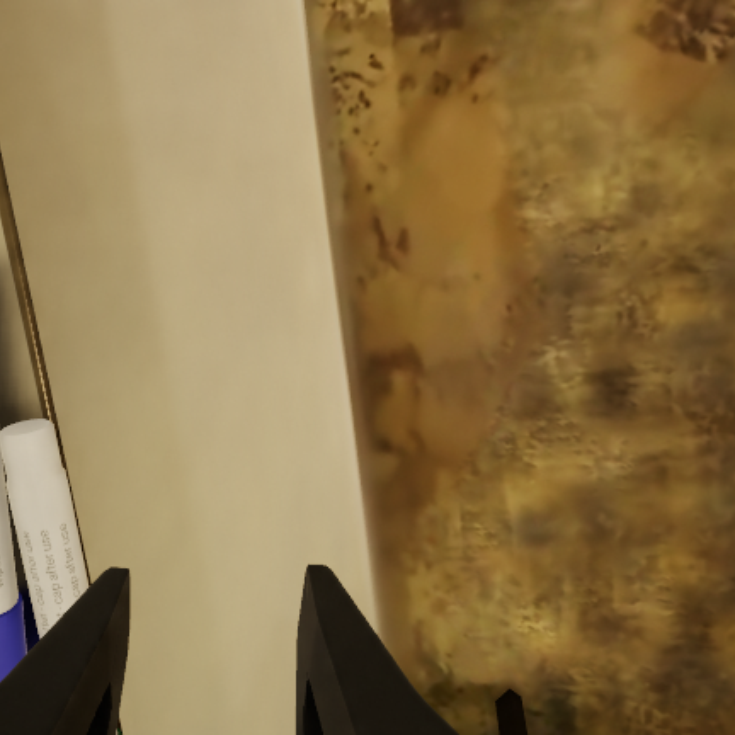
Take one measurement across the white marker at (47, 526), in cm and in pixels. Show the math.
Actual size ≈ 1.5 cm
Edges: (17, 533), (75, 520)
Size in the image = √((75 − 17)² + (533 − 520)²) = 59 px
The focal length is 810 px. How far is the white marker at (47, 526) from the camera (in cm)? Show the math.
Distance from the camera = focal length × actual size ÷ size in the image = 810 × 1.5 ÷ 59 = 20.6 cm
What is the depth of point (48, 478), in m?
0.21
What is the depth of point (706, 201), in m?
0.89
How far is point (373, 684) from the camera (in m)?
0.08
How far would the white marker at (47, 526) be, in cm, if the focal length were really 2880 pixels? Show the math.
Distance from the camera = focal length × actual size ÷ size in the image = 2880 × 1.5 ÷ 59 = 73.2 cm
